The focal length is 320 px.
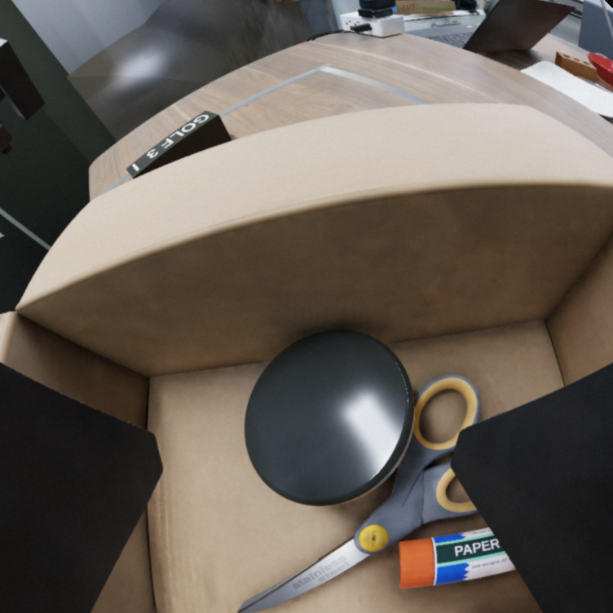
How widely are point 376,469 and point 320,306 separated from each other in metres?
0.08

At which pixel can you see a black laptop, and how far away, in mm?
[472,39], 463 mm

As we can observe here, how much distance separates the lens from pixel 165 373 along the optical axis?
0.23m

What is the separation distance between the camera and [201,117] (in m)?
0.37

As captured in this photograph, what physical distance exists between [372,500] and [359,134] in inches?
7.47

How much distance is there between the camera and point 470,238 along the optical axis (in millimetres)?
113

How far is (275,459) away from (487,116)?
20.5cm

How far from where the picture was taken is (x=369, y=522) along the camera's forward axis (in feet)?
0.46

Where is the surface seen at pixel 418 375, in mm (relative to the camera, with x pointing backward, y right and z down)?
(-186, 69, 41)

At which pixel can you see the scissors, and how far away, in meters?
(421, 502), 0.138 meters

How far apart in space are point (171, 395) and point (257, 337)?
9.8cm

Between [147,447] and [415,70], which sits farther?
[415,70]

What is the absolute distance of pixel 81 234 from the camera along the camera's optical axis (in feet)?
0.47

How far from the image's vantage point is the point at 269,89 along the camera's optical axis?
46.1cm

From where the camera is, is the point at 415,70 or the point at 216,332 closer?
the point at 216,332

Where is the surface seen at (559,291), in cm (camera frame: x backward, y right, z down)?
(-14.8, 14.7, -1.4)

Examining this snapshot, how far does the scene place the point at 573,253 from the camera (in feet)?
0.39

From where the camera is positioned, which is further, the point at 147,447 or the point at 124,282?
the point at 124,282

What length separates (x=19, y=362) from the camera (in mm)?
121
